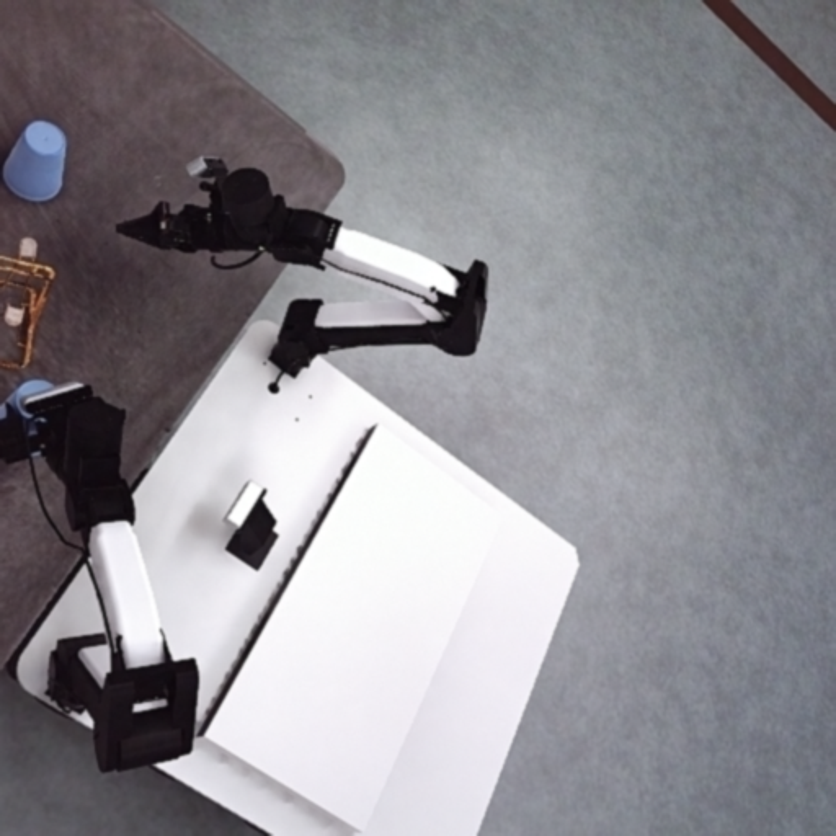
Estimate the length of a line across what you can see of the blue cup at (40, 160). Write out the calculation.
Real size ≈ 8.0 cm
Edges: (8, 157), (63, 163)
Size in pixels = √((63 - 8)² + (163 - 157)²) = 55 px
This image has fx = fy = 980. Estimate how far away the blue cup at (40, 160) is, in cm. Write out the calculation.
Distance = focal length · real size / size in pixels = 980 · 8.0 / 55 = 142.5 cm
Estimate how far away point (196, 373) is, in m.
1.508
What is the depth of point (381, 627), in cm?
149.4
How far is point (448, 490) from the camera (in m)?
1.632
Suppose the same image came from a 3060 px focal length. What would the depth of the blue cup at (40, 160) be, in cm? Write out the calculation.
Distance = focal length · real size / size in pixels = 3060 · 8.0 / 55 = 445.1 cm
